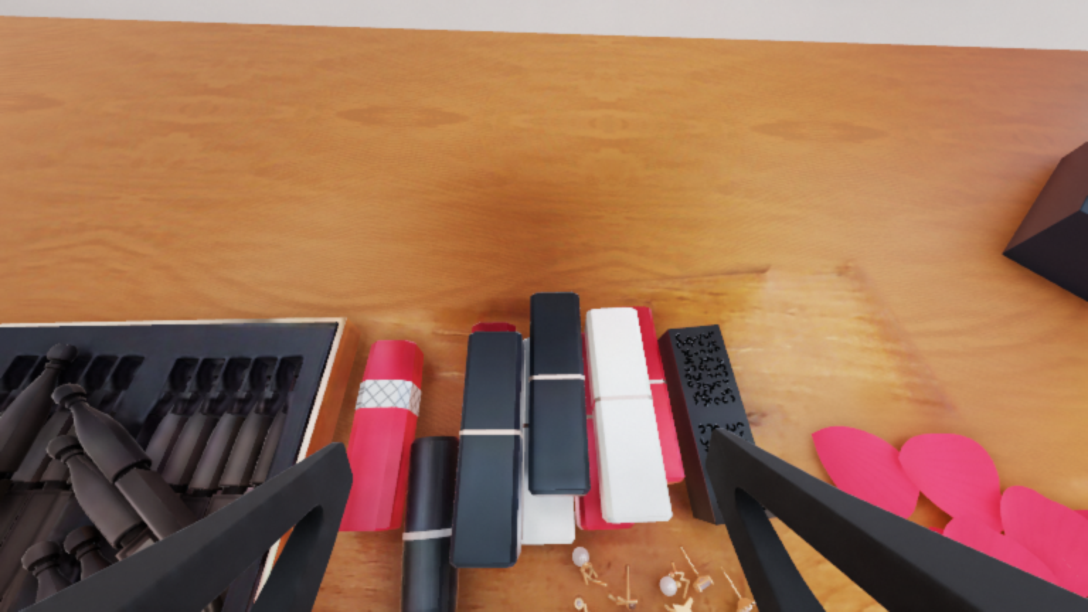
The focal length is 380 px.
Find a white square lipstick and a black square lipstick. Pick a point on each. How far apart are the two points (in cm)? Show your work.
White square lipstick: at (632, 434), depth ≈ 12.9 cm
Black square lipstick: at (486, 371), depth ≈ 13.6 cm
Offset across the image ≈ 5.5 cm
Depth offset = 13.6 - 12.9 = 0.7 cm
Distance = sqrt(offset across the image^2 + depth offset^2) = sqrt(5.5^2 + 0.7^2) = 5.5 cm
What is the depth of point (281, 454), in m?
0.148
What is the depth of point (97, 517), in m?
0.130
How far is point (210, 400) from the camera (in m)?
0.158
